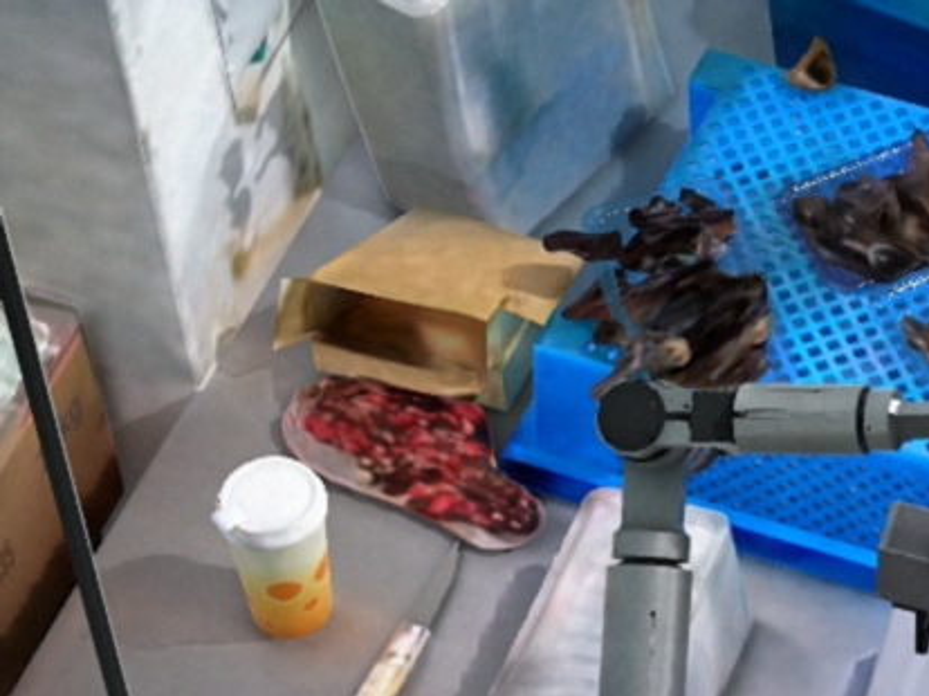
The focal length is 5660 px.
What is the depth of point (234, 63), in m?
4.856
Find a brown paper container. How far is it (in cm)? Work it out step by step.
Pixel: (470, 304)
Endpoints: (406, 387), (445, 211)
Size in the image = sqrt((445 - 406)**2 + (387 - 211)**2) = 180 px
Actual size ~ 15.8 cm
Distance from the camera = focal length * actual size / size in the image = 5660 * 15.8 / 180 = 496.8 cm
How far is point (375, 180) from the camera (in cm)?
511.7
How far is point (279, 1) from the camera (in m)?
4.911
